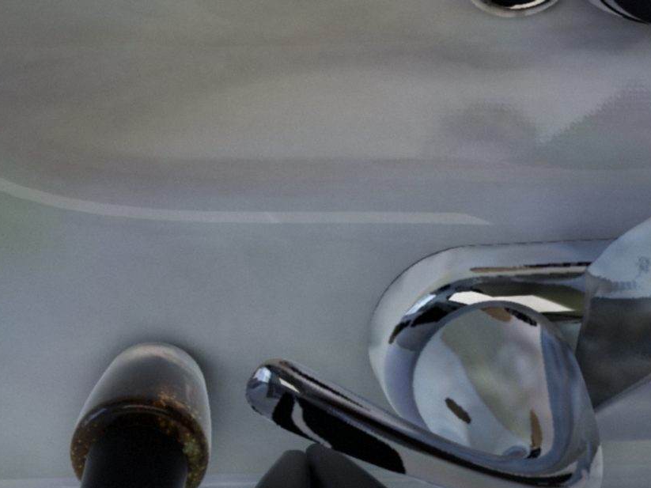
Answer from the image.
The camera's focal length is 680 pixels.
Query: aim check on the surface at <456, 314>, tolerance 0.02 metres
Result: no
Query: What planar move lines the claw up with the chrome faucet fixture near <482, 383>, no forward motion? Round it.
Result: right by 0.04 metres, up by 0.01 metres
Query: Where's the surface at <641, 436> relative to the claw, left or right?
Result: right
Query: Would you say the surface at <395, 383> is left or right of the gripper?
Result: right
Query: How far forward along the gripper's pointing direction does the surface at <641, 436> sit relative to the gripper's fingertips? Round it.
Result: 0.03 metres
